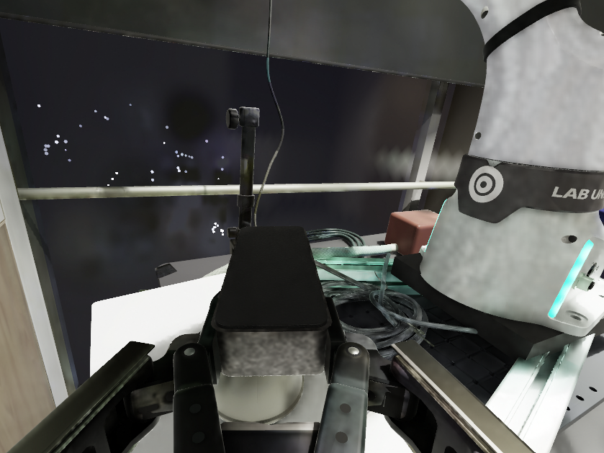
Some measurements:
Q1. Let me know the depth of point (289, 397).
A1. Approx. 7.8 inches.

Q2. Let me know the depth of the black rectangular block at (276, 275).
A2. Approx. 6.6 inches.

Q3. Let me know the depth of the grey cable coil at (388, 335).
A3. Approx. 12.8 inches.

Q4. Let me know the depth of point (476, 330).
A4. Approx. 12.7 inches.

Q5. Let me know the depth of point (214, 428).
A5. Approx. 3.0 inches.

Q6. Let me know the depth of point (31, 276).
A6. Approx. 32.8 inches.

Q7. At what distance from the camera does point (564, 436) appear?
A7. Approx. 10.9 inches.

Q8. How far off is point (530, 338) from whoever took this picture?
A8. Approx. 11.3 inches.

